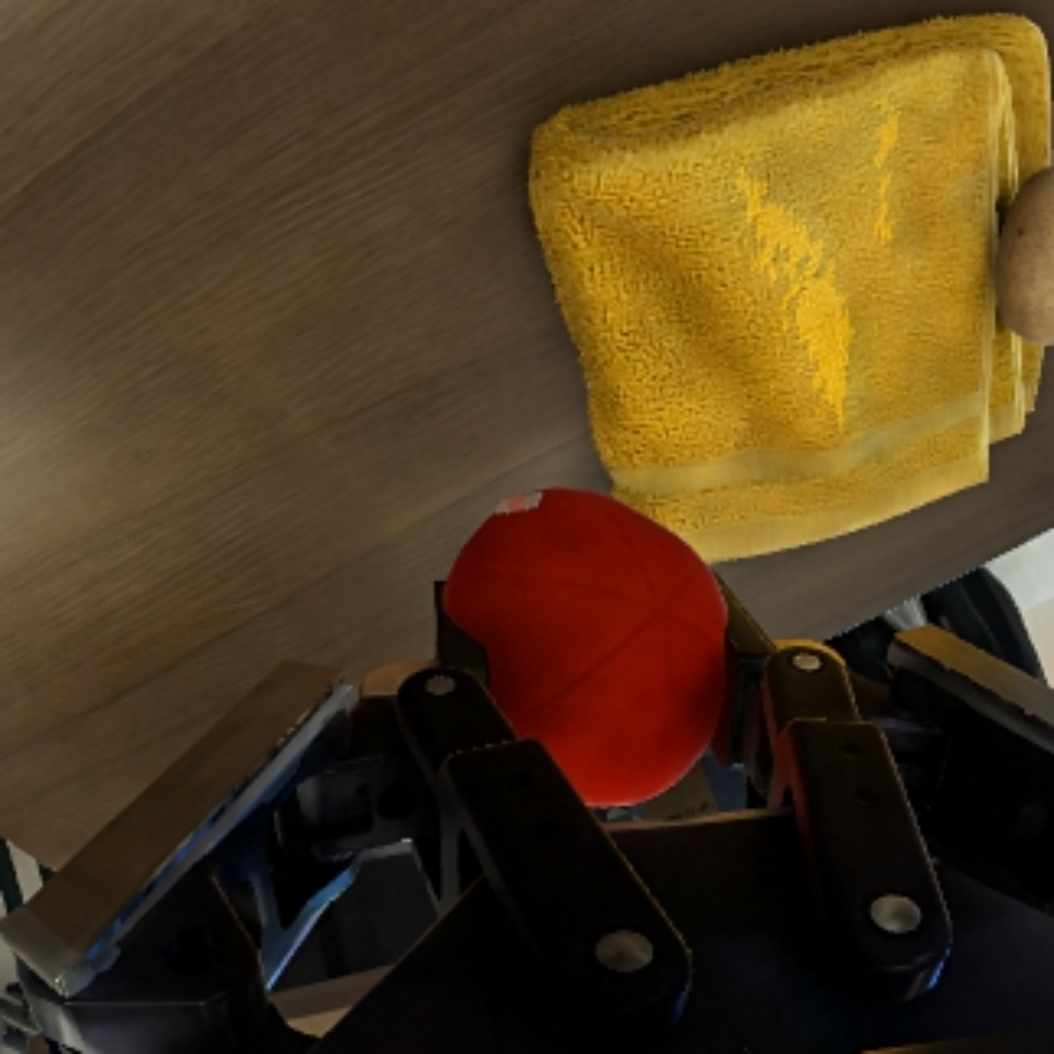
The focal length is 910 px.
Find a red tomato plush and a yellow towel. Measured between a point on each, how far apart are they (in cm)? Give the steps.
Red tomato plush: pixel (598, 696), depth: about 12.9 cm
Yellow towel: pixel (827, 279), depth: about 25.7 cm
Gap across the image: about 14.9 cm
Depth gap = 25.7 - 12.9 = 12.8 cm
Straight-line distance = sqrt(gap across the image^2 + depth gap^2) = sqrt(14.9^2 + 12.8^2) = 19.6 cm
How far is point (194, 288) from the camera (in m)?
0.276
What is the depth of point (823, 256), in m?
0.251
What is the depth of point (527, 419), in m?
0.313
